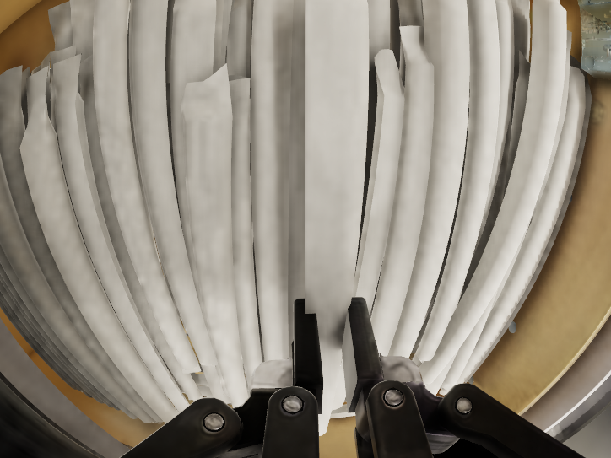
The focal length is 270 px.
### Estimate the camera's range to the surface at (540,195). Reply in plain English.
The surface at (540,195) has a depth from the camera of 94 millimetres.

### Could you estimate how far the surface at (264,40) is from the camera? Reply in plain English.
The estimated depth of the surface at (264,40) from the camera is 72 millimetres.

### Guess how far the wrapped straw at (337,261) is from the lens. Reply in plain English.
Along the camera's viewing axis, the wrapped straw at (337,261) is 77 millimetres out.

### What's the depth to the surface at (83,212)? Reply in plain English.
The surface at (83,212) sits 72 millimetres from the camera.

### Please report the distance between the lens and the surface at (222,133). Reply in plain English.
Along the camera's viewing axis, the surface at (222,133) is 73 millimetres out.

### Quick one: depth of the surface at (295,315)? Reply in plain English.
The depth of the surface at (295,315) is 85 millimetres.

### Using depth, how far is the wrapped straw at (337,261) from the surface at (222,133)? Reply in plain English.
The distance separating the wrapped straw at (337,261) and the surface at (222,133) is roughly 51 millimetres.

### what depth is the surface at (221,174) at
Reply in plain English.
The surface at (221,174) lies at roughly 79 millimetres from the camera.

